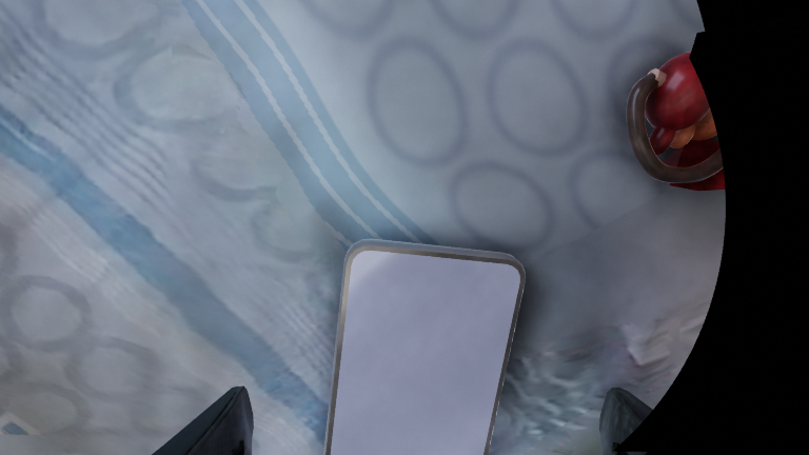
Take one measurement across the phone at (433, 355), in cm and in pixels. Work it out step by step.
Physical span ≈ 7.5 cm
Edges: (335, 345), (507, 363)
Span in pixels = sqrt((507 - 335)^2 + (363 - 345)^2) = 173 px
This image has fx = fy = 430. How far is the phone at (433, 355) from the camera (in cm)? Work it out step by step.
Distance = focal length * physical span / span in pixels = 430 * 7.5 / 173 = 18.6 cm
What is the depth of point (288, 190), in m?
0.17
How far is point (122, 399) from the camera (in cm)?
18.1
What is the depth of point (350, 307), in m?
0.17
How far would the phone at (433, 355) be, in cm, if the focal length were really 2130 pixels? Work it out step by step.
Distance = focal length * physical span / span in pixels = 2130 * 7.5 / 173 = 92.3 cm
